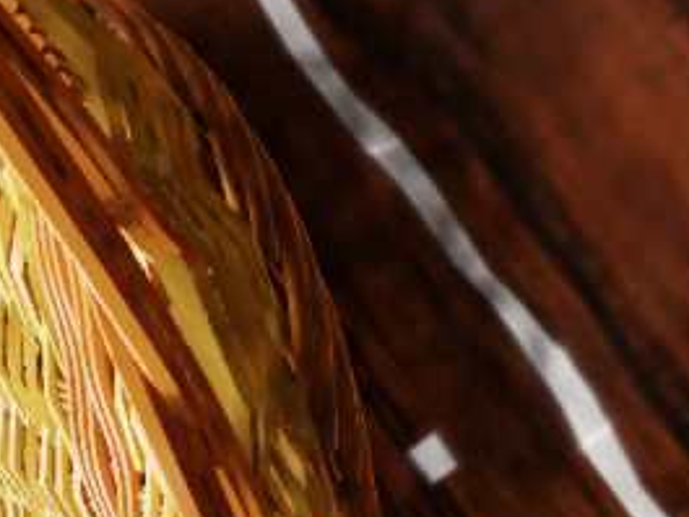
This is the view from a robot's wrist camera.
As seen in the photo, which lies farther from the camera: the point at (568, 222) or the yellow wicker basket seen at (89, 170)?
the point at (568, 222)
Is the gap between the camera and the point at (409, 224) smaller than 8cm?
nope
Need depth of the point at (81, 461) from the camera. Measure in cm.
16.1cm
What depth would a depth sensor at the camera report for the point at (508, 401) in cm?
13.3cm
